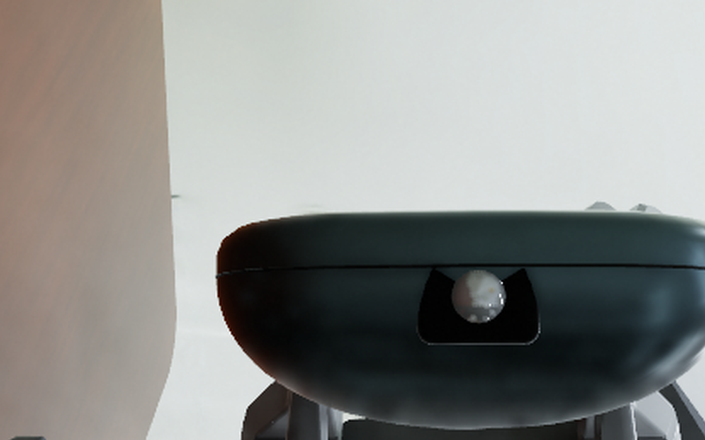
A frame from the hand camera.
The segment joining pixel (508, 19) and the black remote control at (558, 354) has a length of 616 mm.
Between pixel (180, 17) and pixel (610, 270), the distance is 655 mm.
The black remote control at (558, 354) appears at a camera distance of 97 mm.
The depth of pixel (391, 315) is 97 mm.
